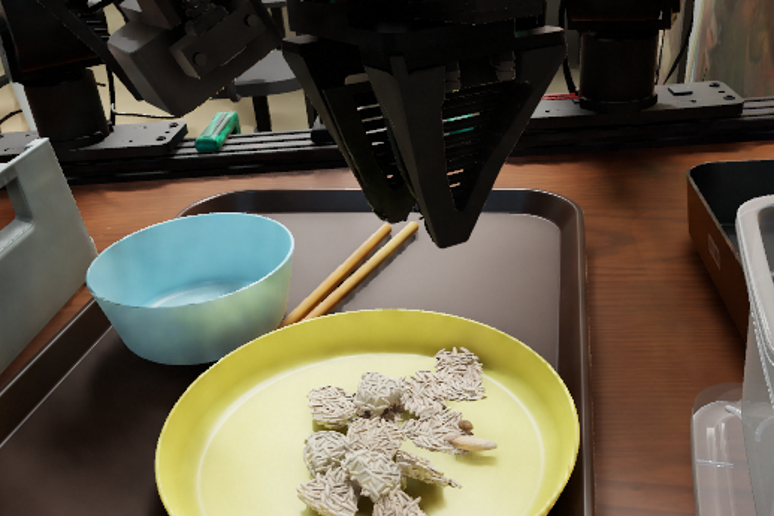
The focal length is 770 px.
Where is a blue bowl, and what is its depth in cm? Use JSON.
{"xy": [192, 316], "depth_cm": 39.9}
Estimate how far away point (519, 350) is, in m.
0.38
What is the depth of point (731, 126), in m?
0.65
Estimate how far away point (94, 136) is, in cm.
70.9
